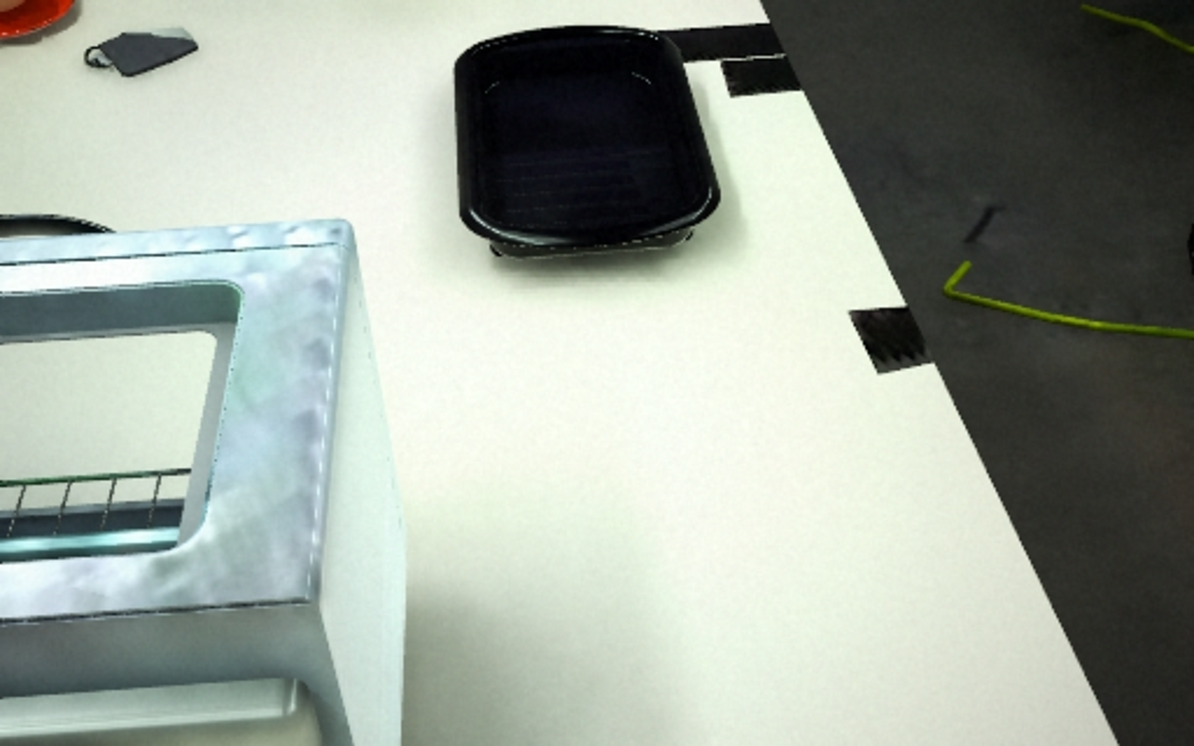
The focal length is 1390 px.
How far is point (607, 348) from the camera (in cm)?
75.9
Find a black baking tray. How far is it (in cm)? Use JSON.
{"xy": [579, 166], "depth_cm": 88.9}
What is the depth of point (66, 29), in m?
1.05
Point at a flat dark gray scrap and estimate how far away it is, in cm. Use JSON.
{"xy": [120, 54], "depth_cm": 101.2}
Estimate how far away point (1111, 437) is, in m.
1.77
